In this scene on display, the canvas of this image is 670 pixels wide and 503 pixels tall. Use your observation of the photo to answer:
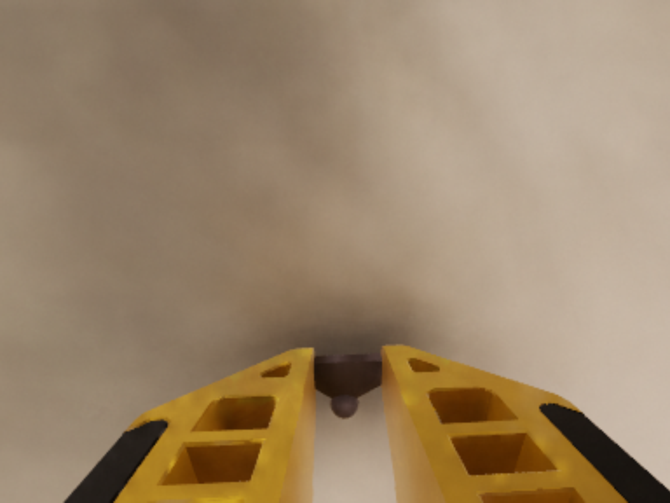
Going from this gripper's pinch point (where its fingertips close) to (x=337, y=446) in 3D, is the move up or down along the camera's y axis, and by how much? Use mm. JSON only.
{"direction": "down", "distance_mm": 30}

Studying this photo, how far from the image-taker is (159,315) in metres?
0.10

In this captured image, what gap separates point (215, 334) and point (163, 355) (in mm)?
15

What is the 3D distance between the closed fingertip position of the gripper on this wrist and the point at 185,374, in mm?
42

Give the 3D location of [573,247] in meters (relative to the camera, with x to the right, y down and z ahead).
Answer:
(0.053, -0.001, 0.094)

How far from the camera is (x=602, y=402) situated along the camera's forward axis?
117 millimetres

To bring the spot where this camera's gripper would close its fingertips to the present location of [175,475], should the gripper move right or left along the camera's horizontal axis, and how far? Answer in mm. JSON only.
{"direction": "left", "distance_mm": 23}

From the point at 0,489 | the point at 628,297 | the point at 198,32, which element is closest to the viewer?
the point at 198,32

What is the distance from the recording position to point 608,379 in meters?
0.11

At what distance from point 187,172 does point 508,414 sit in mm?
71

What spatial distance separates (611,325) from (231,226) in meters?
0.10

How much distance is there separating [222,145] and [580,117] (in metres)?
0.07

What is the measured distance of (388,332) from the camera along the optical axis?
0.338 feet

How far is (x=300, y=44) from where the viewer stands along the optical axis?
7.4 cm

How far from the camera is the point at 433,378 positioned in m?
0.07

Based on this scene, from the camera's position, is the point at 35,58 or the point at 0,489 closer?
the point at 35,58

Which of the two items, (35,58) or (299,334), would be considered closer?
(35,58)

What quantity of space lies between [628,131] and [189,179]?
87mm

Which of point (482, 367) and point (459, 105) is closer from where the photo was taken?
point (459, 105)

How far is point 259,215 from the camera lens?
0.09m

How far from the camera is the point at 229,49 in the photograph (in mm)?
74

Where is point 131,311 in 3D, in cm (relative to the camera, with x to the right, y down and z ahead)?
(-4.6, 1.4, 9.8)

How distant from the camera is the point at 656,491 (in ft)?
0.15

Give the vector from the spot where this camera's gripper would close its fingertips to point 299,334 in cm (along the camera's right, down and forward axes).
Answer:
(-1.1, -0.5, 0.7)

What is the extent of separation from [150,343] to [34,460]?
5.6cm

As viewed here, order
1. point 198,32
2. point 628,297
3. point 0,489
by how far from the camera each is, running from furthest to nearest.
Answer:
point 0,489 → point 628,297 → point 198,32

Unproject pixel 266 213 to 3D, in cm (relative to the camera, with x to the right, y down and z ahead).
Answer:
(-1.4, -0.8, 8.8)
